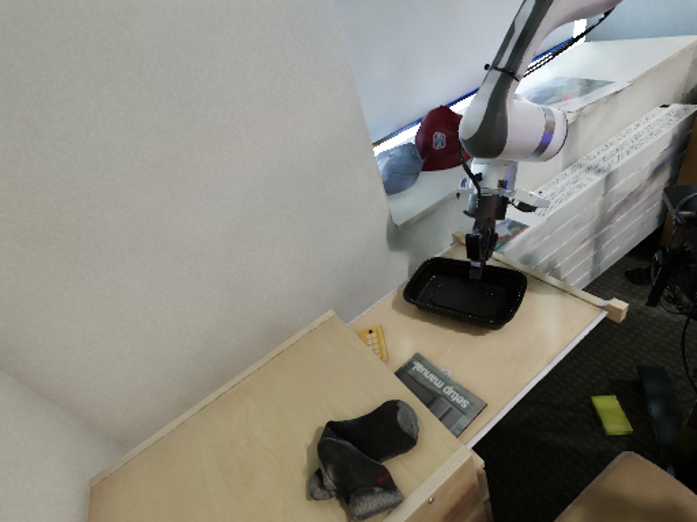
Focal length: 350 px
<question>How far away does the black container at (430, 286) sit from the point where this was shot?
A. 50.7 inches B. 31.1 inches</question>
<answer>B</answer>
<question>the depth at the yellow sponge at (613, 422)?
A. 41.8 inches B. 81.0 inches</question>
<answer>A</answer>
<question>Need depth of the spot at (10, 90) from the camera.
A. 32.7 inches B. 17.9 inches</question>
<answer>B</answer>
<question>Is the spot at (67, 282) less than 10 inches from the camera?
A. No B. Yes</question>
<answer>A</answer>
<question>At what distance from the camera does the spot at (584, 494) appear?
A. 26.0 inches B. 17.2 inches</question>
<answer>B</answer>
